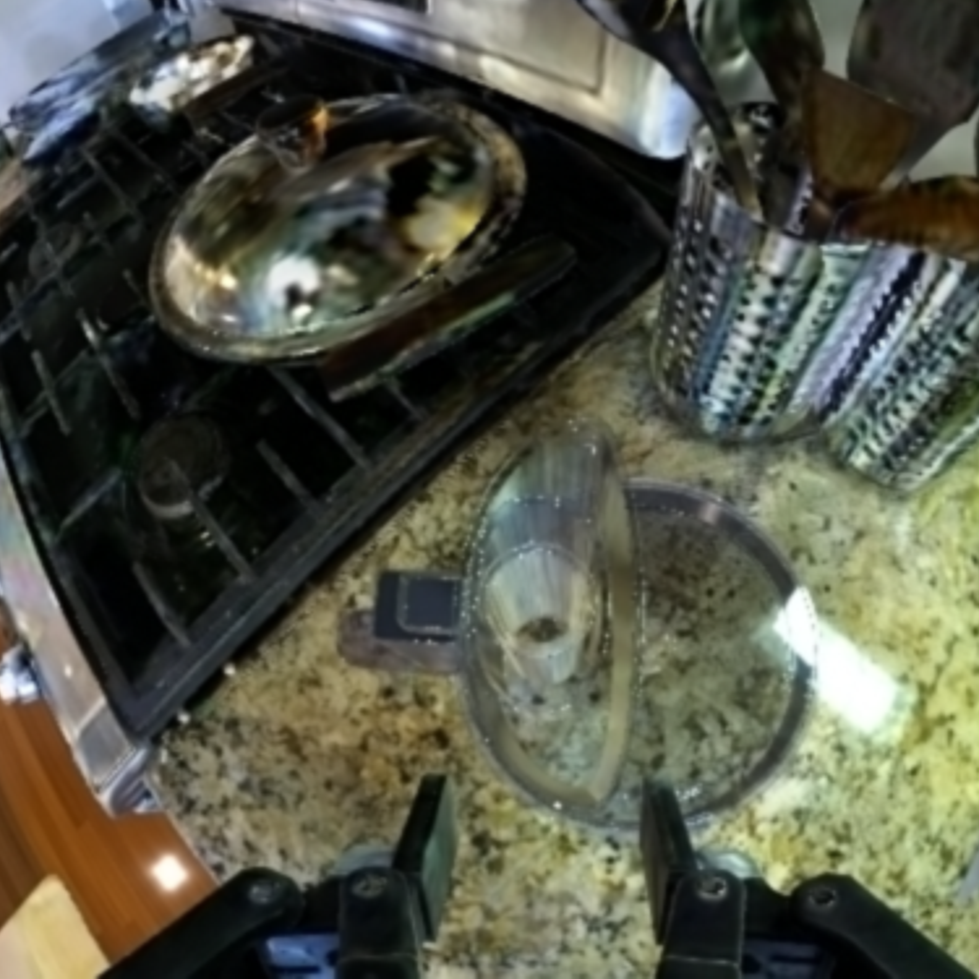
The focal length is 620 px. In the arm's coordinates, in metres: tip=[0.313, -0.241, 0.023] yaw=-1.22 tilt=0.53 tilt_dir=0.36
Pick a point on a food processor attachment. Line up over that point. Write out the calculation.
Food processor attachment: pixel (567, 674)
Where the gripper would land: (552, 791)
Gap right in the image ≈ 0.006 m
Gap up in the image ≈ 0.039 m
Image right, in the arm's axes = (cos(yaw), sin(yaw)) = (cos(-1.22), sin(-1.22)) = (0.344, -0.939)
Image up, in the arm's axes = (-sin(yaw), cos(yaw)) = (0.939, 0.344)
Move = gap right * image right + gap up * image up = 0.006 * (0.344, -0.939) + 0.039 * (0.939, 0.344) = (0.039, 0.008) m
New position = tip + move = (0.313, -0.241) + (0.039, 0.008) = (0.352, -0.233) m
Length of the move = sqrt(0.039^2 + 0.008^2) = 0.040 m
Lined up already (within 0.02 m)? 0.040 >= 0.02, so no
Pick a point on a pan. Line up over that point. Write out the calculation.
Pan: pixel (460, 291)
Where the gripper would land: (552, 791)
Gap right in the image ≈ -0.044 m
Gap up in the image ≈ 0.214 m
Image right, in the arm's axes = (cos(yaw), sin(yaw)) = (cos(-1.22), sin(-1.22)) = (0.344, -0.939)
Image up, in the arm's axes = (-sin(yaw), cos(yaw)) = (0.939, 0.344)
Move = gap right * image right + gap up * image up = -0.044 * (0.344, -0.939) + 0.214 * (0.939, 0.344) = (0.186, 0.115) m
New position = tip + move = (0.313, -0.241) + (0.186, 0.115) = (0.499, -0.126) m
Length of the move = sqrt(0.186^2 + 0.115^2) = 0.219 m
Lined up already (within 0.02 m)? 0.219 >= 0.02, so no
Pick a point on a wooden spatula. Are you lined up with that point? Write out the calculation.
Wooden spatula: pixel (865, 147)
Where the gripper would land: (552, 791)
Gap right in the image ≈ 0.140 m
Gap up in the image ≈ 0.244 m
Image right, in the arm's axes = (cos(yaw), sin(yaw)) = (cos(-1.22), sin(-1.22)) = (0.344, -0.939)
Image up, in the arm's axes = (-sin(yaw), cos(yaw)) = (0.939, 0.344)
Move = gap right * image right + gap up * image up = 0.140 * (0.344, -0.939) + 0.244 * (0.939, 0.344) = (0.277, -0.048) m
New position = tip + move = (0.313, -0.241) + (0.277, -0.048) = (0.590, -0.289) m
Length of the move = sqrt(0.277^2 + (-0.048)^2) = 0.281 m
Lined up (within 0.02 m)? 0.281 >= 0.02, so no
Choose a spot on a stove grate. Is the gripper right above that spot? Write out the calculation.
Stove grate: pixel (479, 392)
Where the gripper would land: (552, 791)
Gap right in the image ≈ -0.050 m
Gap up in the image ≈ 0.228 m
Image right, in the arm's axes = (cos(yaw), sin(yaw)) = (cos(-1.22), sin(-1.22)) = (0.344, -0.939)
Image up, in the arm's axes = (-sin(yaw), cos(yaw)) = (0.939, 0.344)
Move = gap right * image right + gap up * image up = -0.050 * (0.344, -0.939) + 0.228 * (0.939, 0.344) = (0.197, 0.125) m
New position = tip + move = (0.313, -0.241) + (0.197, 0.125) = (0.510, -0.116) m
Length of the move = sqrt(0.197^2 + 0.125^2) = 0.233 m
Lined up (within 0.02 m)? 0.233 >= 0.02, so no
